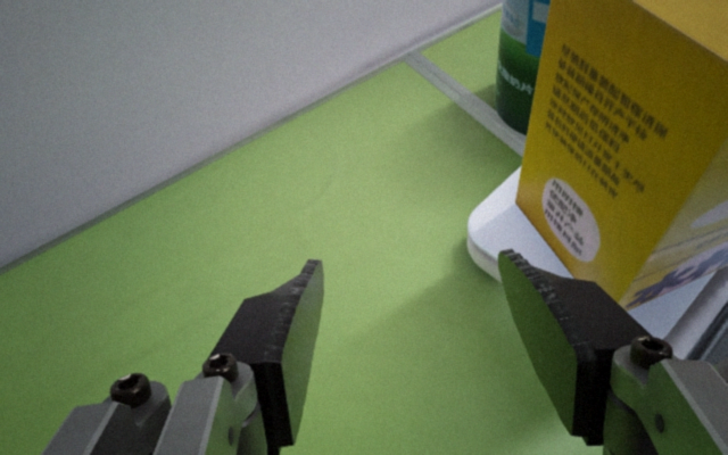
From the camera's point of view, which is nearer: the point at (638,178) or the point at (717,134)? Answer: point at (717,134)
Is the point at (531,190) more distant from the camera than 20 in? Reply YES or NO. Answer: NO
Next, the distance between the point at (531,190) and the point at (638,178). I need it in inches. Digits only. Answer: 3.7
